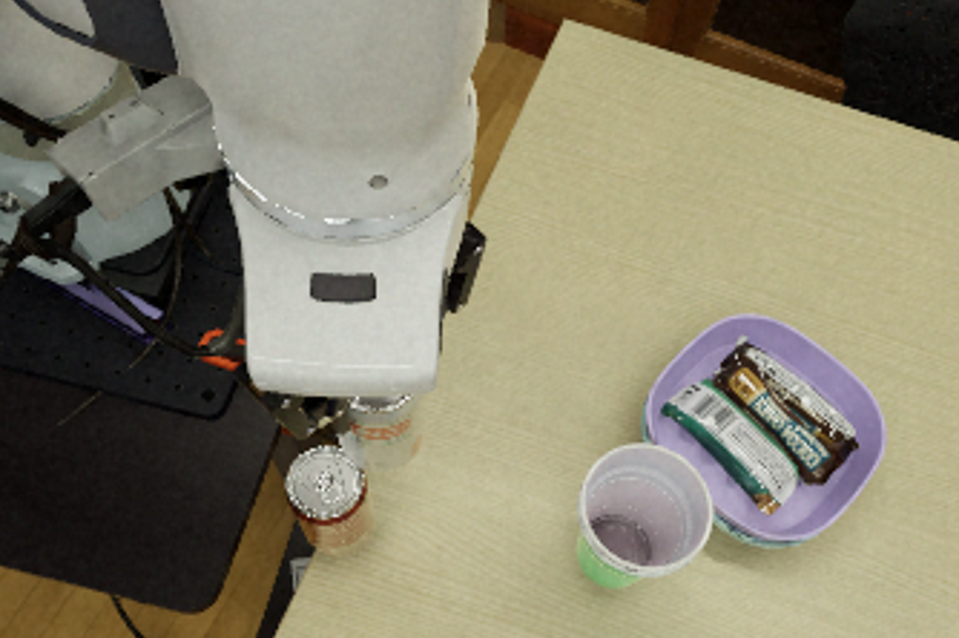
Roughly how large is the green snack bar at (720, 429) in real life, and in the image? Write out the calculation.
Real size ~ 12.5 cm
Edges: (681, 391), (789, 496)
Size in pixels = sqrt((789 - 681)**2 + (496 - 391)**2) = 151 px
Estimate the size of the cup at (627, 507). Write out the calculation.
Real size ~ 9.7 cm
Edges: (580, 507), (712, 507)
Size in pixels = 712 - 580 = 132 px
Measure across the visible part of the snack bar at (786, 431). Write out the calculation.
Real size ~ 12.5 cm
Edges: (726, 367), (829, 477)
Size in pixels = sqrt((829 - 726)**2 + (477 - 367)**2) = 151 px
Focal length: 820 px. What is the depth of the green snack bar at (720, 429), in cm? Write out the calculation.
Distance = focal length * real size / size in pixels = 820 * 12.5 / 151 = 67.9 cm
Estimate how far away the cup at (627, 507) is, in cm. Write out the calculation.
Distance = focal length * real size / size in pixels = 820 * 9.7 / 132 = 60.3 cm
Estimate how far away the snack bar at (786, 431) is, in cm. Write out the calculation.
Distance = focal length * real size / size in pixels = 820 * 12.5 / 151 = 67.9 cm
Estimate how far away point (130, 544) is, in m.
0.621
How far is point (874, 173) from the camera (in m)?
0.866
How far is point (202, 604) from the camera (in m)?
0.608
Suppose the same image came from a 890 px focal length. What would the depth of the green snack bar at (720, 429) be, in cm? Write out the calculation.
Distance = focal length * real size / size in pixels = 890 * 12.5 / 151 = 73.7 cm
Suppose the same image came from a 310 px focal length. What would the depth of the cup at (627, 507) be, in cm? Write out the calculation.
Distance = focal length * real size / size in pixels = 310 * 9.7 / 132 = 22.8 cm
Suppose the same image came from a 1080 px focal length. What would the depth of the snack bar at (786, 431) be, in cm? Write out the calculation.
Distance = focal length * real size / size in pixels = 1080 * 12.5 / 151 = 89.4 cm
